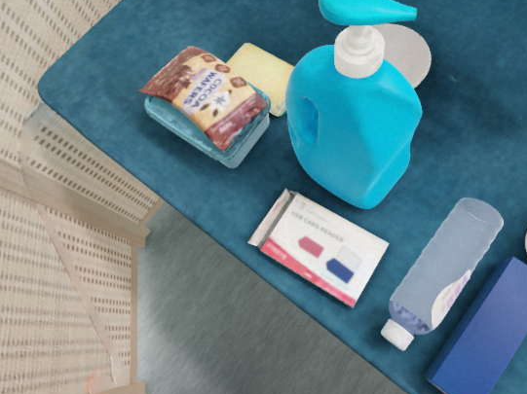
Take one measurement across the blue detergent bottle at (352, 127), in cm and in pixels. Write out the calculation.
Actual size ≈ 13.1 cm
Endpoints: (285, 109), (409, 143)
Size in the image = sqrt((409 - 285)^2 + (143 - 109)^2) = 129 px
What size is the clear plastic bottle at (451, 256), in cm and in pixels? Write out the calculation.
Actual size ≈ 16.5 cm
Endpoints: (403, 327), (488, 204)
Size in the image = sqrt((488 - 403)^2 + (327 - 204)^2) = 150 px
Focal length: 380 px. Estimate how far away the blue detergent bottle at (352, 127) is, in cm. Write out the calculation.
Distance = focal length * actual size / size in the image = 380 * 13.1 / 129 = 38.6 cm
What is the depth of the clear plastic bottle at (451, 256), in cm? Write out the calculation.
Distance = focal length * actual size / size in the image = 380 * 16.5 / 150 = 41.8 cm
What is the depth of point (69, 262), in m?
0.922
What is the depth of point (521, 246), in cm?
45.1
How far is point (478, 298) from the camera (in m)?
0.423
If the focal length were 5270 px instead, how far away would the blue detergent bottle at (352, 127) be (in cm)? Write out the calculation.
Distance = focal length * actual size / size in the image = 5270 * 13.1 / 129 = 535.2 cm
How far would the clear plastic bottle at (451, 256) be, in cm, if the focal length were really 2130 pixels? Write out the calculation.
Distance = focal length * actual size / size in the image = 2130 * 16.5 / 150 = 234.3 cm
